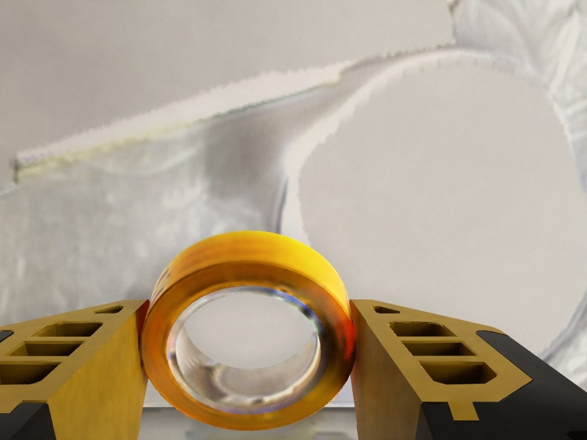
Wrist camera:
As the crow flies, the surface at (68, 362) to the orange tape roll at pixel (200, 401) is 0.05 m.
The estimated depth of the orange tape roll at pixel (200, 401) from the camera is 0.14 m.
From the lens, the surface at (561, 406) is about 0.09 m away.
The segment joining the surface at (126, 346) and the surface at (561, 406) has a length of 0.08 m.
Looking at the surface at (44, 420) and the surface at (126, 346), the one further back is the surface at (126, 346).
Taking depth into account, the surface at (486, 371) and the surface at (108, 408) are 0.07 m apart.
